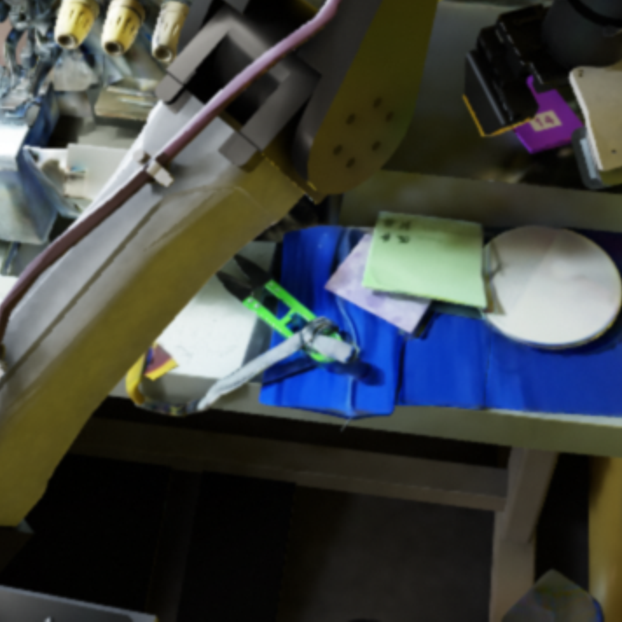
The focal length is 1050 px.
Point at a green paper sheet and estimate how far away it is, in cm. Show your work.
Position in the image: (395, 255)
Edges: (370, 247), (481, 266)
Span in the image = √((481 − 370)² + (266 − 247)²) = 113 px
True span ≈ 7.5 cm
Depth = focal length × true span ÷ span in the image = 1050 × 7.5 ÷ 113 = 69.7 cm
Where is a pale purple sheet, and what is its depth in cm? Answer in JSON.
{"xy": [381, 304], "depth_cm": 68.1}
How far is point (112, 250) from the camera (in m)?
0.434
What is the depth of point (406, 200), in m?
0.756
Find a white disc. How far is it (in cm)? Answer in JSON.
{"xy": [561, 289], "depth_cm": 69.0}
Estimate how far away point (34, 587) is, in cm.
127.9
